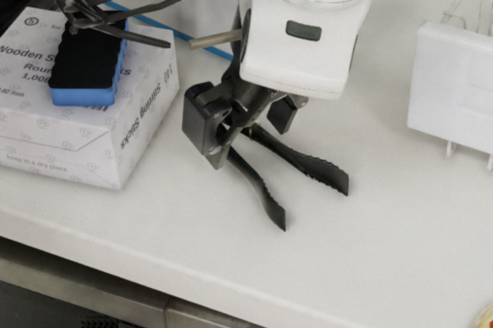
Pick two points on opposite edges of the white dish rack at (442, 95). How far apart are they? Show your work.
Physical span ≈ 12.5 cm
Edge pixels: (449, 6), (449, 156)
Apparent span = 156 − 6 = 150 px
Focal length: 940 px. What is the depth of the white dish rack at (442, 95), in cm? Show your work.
Distance = focal length × physical span / apparent span = 940 × 12.5 / 150 = 78.3 cm
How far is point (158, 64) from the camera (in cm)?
81.3
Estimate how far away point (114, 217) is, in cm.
76.2
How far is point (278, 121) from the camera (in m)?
0.770
